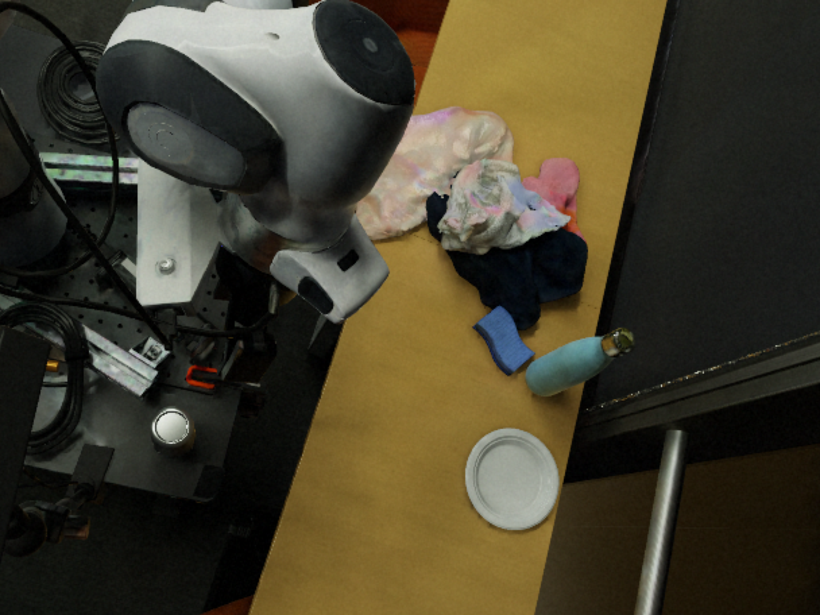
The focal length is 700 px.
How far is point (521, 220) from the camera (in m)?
1.228
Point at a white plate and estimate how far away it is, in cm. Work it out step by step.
Pixel: (498, 460)
Opposite edges: (512, 428), (512, 530)
Span in the image = 530 - 428 = 102 px
Actual span ≈ 17.3 cm
Depth = focal length · actual span / span in the image = 700 · 17.3 / 102 = 118.7 cm
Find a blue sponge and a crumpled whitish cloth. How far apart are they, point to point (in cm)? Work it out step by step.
Blue sponge: pixel (506, 331), depth ≈ 125.2 cm
Crumpled whitish cloth: pixel (474, 221), depth ≈ 114.6 cm
Offset in the image plane ≈ 18.6 cm
Depth offset = 125.2 - 114.6 = 10.6 cm
Distance = √(offset in the image plane² + depth offset²) = √(18.6² + 10.6²) = 21.4 cm
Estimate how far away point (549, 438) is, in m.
1.253
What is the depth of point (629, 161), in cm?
142.7
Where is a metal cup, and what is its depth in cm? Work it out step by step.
Pixel: (165, 437)
Opposite edges: (149, 432), (195, 432)
Span in the image = 195 - 149 = 46 px
Actual span ≈ 5.4 cm
Depth = focal length · actual span / span in the image = 700 · 5.4 / 46 = 82.2 cm
